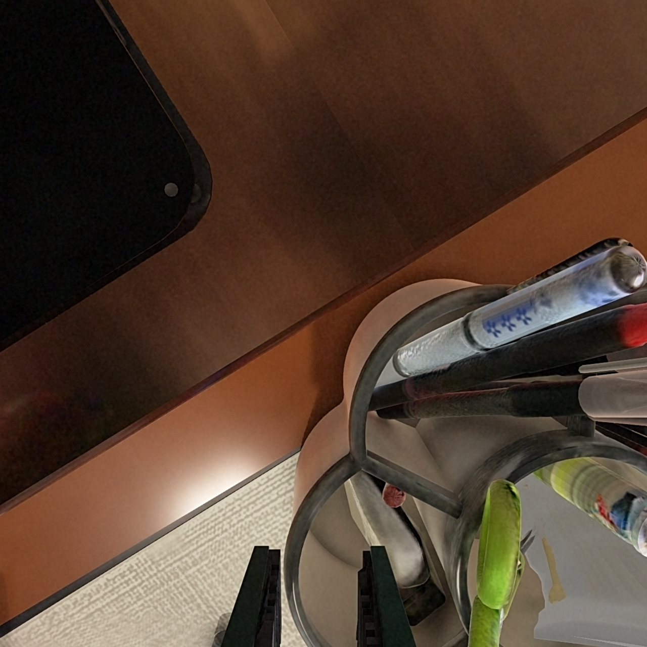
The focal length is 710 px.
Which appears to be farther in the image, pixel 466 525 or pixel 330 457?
pixel 330 457

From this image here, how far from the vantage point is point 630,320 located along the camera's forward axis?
6.22 inches

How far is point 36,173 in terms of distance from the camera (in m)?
0.636

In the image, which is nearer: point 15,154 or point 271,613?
point 271,613

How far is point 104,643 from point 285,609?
79mm

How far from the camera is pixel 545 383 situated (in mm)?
187

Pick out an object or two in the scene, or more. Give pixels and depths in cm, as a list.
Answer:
- white pen (603,277): 15.7 cm
- red-tipped black pen (604,339): 16.4 cm
- green scissors (496,542): 15.3 cm

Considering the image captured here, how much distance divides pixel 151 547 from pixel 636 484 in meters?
0.191

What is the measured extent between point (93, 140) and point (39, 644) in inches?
17.81

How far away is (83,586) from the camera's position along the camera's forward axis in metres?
0.299

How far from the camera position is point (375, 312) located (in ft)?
0.859

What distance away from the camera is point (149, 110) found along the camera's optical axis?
62.8cm

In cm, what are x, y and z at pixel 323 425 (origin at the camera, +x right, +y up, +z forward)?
(0.0, -3.8, 26.6)

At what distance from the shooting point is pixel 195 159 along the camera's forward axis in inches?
29.02

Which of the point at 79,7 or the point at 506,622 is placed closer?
the point at 506,622

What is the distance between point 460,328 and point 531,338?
0.023 meters

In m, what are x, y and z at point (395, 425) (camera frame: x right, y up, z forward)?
(0.027, -0.038, 0.266)

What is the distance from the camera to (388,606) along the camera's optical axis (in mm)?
165
